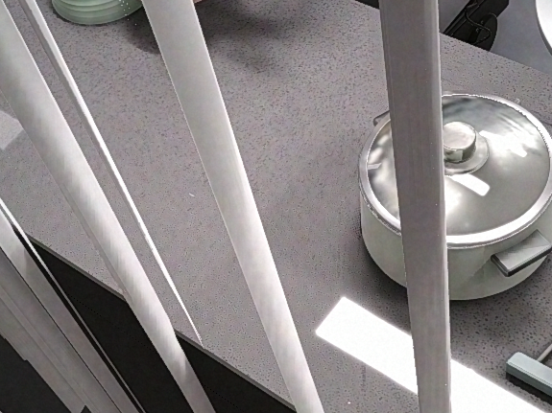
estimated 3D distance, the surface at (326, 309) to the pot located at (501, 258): 0.24 meters
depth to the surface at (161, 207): 1.32 meters
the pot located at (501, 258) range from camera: 1.06 meters
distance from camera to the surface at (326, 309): 1.18 meters
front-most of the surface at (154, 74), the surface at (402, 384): the surface at (402, 384)
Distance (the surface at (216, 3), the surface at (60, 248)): 0.51 meters
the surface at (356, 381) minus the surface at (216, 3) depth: -0.44 meters
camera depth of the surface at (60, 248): 1.31 meters
